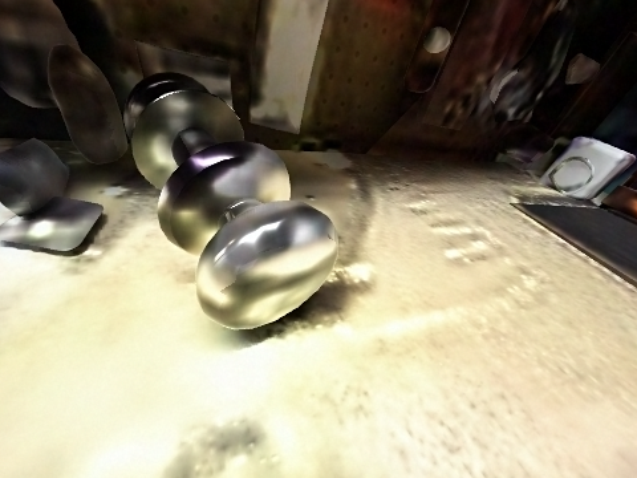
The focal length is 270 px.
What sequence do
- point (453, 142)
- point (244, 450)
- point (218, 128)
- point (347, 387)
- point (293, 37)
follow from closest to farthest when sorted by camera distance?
point (244, 450)
point (347, 387)
point (218, 128)
point (293, 37)
point (453, 142)

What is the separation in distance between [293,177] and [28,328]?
216mm

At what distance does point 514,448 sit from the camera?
0.121 meters

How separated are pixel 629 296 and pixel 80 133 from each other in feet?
1.442

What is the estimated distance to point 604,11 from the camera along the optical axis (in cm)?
43.7

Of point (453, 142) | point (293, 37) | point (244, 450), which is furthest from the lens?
point (453, 142)

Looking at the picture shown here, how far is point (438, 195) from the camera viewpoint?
0.322 meters

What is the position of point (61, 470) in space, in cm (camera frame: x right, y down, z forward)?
(-7.8, 7.0, 7.2)

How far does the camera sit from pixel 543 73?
0.396m

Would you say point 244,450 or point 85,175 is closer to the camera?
point 244,450

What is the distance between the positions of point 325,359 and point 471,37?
372 mm

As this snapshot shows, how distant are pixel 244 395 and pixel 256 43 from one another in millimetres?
274

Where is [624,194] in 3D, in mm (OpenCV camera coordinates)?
(410, -61, 420)

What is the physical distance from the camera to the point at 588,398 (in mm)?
153

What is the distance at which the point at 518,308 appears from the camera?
0.646 ft

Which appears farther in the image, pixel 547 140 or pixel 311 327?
pixel 547 140

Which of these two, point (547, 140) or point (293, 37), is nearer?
point (293, 37)

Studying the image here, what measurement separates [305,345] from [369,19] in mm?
325

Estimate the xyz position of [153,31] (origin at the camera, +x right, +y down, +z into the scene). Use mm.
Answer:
(-140, -173, 207)

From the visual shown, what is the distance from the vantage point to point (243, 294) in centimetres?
8.2

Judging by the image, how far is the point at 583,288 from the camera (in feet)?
0.791

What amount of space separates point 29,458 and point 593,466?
209mm

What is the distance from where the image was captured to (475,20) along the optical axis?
1.002 feet
